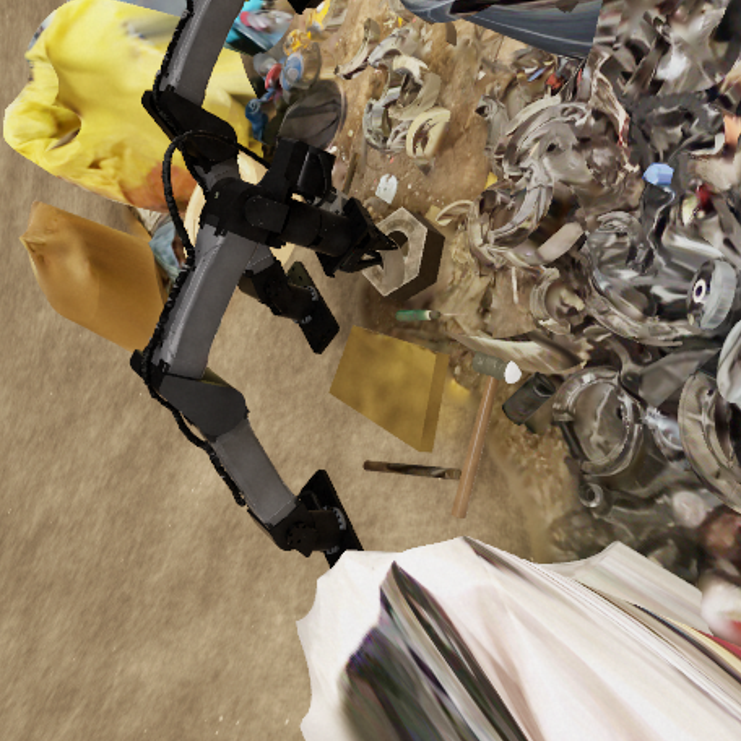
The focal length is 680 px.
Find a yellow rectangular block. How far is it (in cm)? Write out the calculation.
Pixel: (368, 372)
Endpoints: (379, 425), (406, 341)
Apparent size = sqrt((406 - 379)**2 + (425 - 341)**2) = 88 px
Real size ~ 13.8 cm
Distance = focal length * real size / apparent size = 680 * 13.8 / 88 = 106.6 cm
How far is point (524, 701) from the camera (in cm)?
47.9
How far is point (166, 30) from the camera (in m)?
1.411
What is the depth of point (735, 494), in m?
0.655
